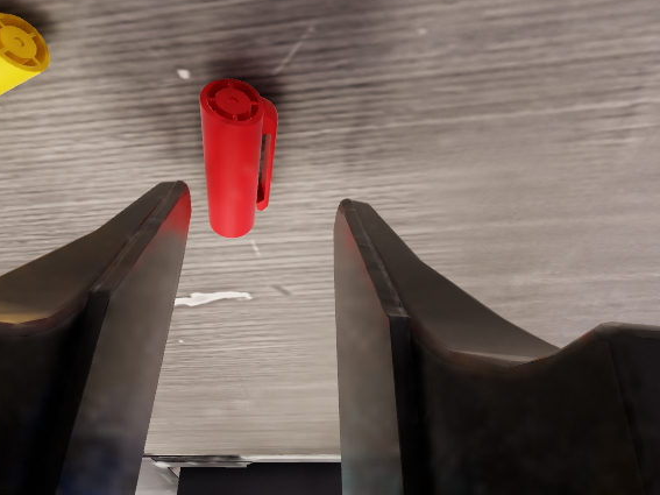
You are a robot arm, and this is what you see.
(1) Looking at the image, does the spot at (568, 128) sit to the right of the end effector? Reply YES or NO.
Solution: YES
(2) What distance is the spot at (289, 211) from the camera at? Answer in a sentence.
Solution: The range from the camera to the spot at (289, 211) is 0.176 metres.
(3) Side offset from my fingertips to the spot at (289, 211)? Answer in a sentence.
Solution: Lining my fingers up with the spot at (289, 211) takes a sideways move of 0.004 metres to the right.
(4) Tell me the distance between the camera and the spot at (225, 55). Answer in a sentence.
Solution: The distance from the camera to the spot at (225, 55) comes out to 0.136 metres.
